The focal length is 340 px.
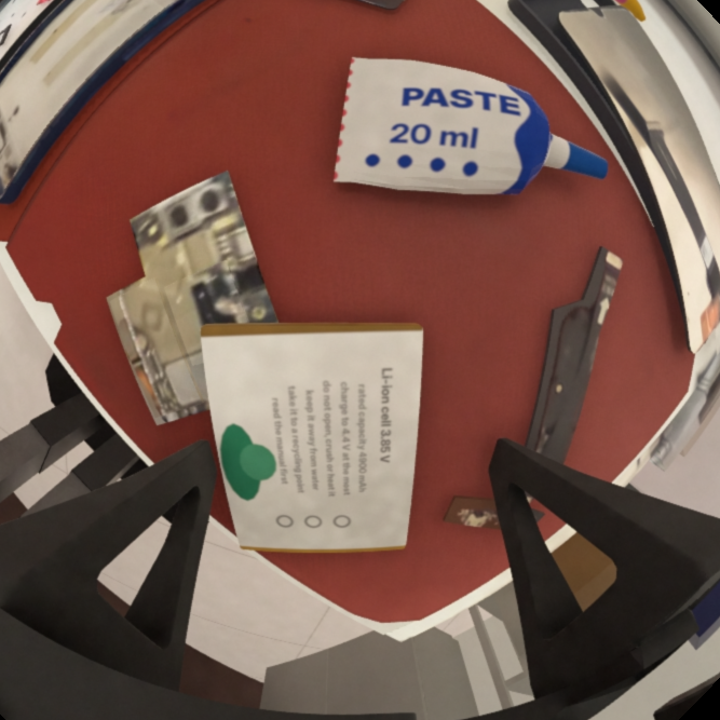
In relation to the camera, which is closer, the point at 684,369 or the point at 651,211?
the point at 651,211

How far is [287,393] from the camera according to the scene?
0.316 ft

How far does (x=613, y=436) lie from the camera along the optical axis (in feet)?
0.39

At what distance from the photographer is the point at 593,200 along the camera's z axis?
94 mm

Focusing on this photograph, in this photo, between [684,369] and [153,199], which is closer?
[153,199]

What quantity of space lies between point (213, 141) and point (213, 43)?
0.04 m

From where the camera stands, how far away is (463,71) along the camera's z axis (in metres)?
0.07

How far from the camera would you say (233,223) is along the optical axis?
3.49 inches

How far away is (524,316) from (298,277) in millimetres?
72

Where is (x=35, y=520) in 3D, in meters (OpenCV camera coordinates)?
(-0.056, 0.029, 0.036)

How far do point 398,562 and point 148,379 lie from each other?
118mm

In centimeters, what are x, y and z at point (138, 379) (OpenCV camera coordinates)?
(-7.2, 0.7, 9.6)

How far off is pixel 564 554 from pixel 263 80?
145.1cm

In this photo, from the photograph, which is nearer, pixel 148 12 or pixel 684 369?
pixel 148 12

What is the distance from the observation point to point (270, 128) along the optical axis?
0.09 m

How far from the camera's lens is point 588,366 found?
0.346 ft

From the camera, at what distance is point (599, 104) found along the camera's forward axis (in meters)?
0.08
